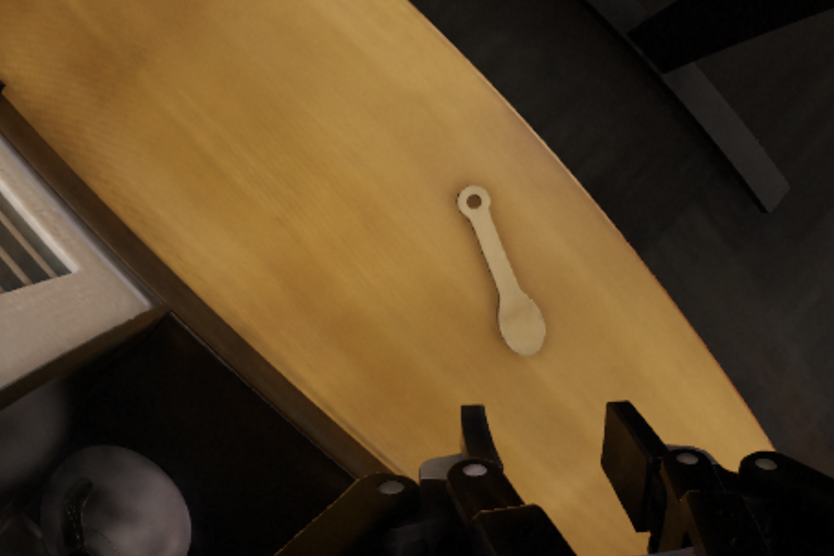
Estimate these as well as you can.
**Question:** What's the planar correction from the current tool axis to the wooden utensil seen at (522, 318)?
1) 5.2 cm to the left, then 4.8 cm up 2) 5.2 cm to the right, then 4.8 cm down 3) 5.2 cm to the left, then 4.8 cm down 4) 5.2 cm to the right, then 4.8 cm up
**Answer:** 2

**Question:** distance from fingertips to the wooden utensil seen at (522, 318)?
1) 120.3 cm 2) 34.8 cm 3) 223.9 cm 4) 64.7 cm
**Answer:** 2

